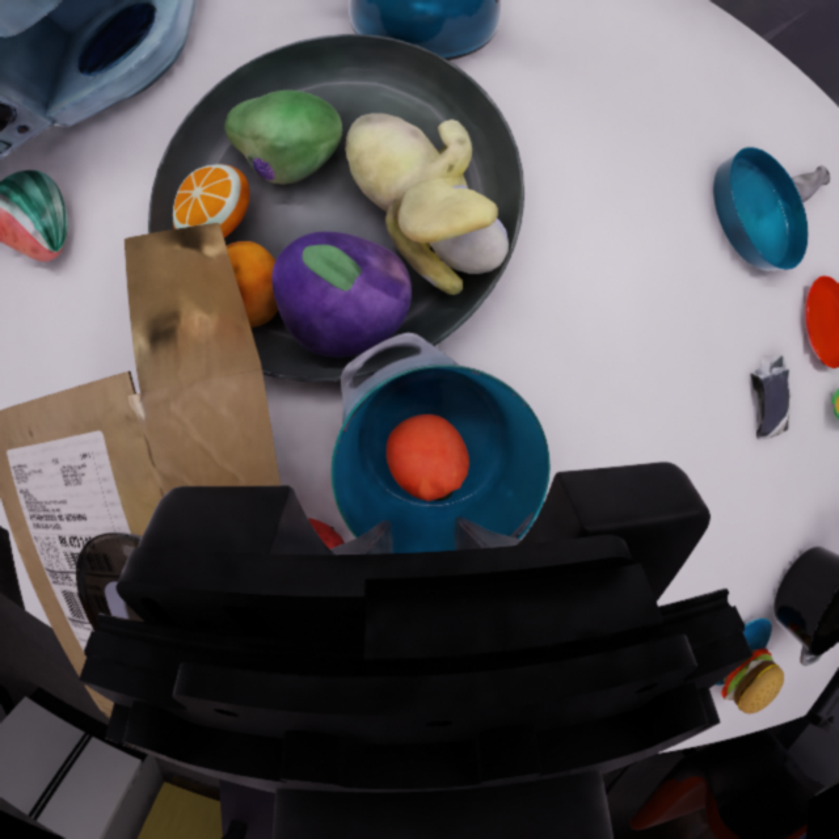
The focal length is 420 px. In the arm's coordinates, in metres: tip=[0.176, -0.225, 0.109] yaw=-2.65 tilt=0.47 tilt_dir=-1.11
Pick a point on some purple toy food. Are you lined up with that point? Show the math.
Purple toy food: at (320, 285)
Going straight down, the gripper lands at: (417, 466)
Gap right in the picture ≈ -0.045 m
Gap up in the picture ≈ 0.103 m
Picture right, in the arm's axes = (cos(yaw), sin(yaw)) = (cos(-2.65), sin(-2.65)) = (-0.882, -0.472)
Picture up, in the arm's axes = (-sin(yaw), cos(yaw)) = (0.472, -0.882)
Move = gap right · picture right + gap up · picture up = -0.045 · (-0.882, -0.472) + 0.103 · (0.472, -0.882) = (0.088, -0.070) m
Goal = tip + move = (0.176, -0.225) + (0.088, -0.070) = (0.264, -0.295) m
Length of the move = √(0.088² + (-0.070)²) = 0.112 m
Lined up (within 0.02 m)? 0.112 ≥ 0.02, so no
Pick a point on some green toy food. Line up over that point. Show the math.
Green toy food: at (296, 146)
Going straight down, the gripper lands at: (417, 466)
Gap right in the picture ≈ -0.061 m
Gap up in the picture ≈ 0.194 m
Picture right, in the arm's axes = (cos(yaw), sin(yaw)) = (cos(-2.65), sin(-2.65)) = (-0.882, -0.472)
Picture up, in the arm's axes = (-sin(yaw), cos(yaw)) = (0.472, -0.882)
Move = gap right · picture right + gap up · picture up = -0.061 · (-0.882, -0.472) + 0.194 · (0.472, -0.882) = (0.145, -0.142) m
Goal = tip + move = (0.176, -0.225) + (0.145, -0.142) = (0.321, -0.367) m
Length of the move = √(0.145² + (-0.142)²) = 0.203 m
Already lined up (within 0.02 m)? 0.203 ≥ 0.02, so no
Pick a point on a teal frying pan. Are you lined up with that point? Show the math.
Teal frying pan: at (776, 220)
Going straight down, the gripper lands at: (417, 466)
Gap right in the picture ≈ 0.352 m
Gap up in the picture ≈ 0.191 m
Picture right, in the arm's axes = (cos(yaw), sin(yaw)) = (cos(-2.65), sin(-2.65)) = (-0.882, -0.472)
Picture up, in the arm's axes = (-sin(yaw), cos(yaw)) = (0.472, -0.882)
Move = gap right · picture right + gap up · picture up = 0.352 · (-0.882, -0.472) + 0.191 · (0.472, -0.882) = (-0.220, -0.335) m
Goal = tip + move = (0.176, -0.225) + (-0.220, -0.335) = (-0.044, -0.560) m
Length of the move = √((-0.220)² + (-0.335)²) = 0.401 m
Lined up (within 0.02 m)? 0.401 ≥ 0.02, so no
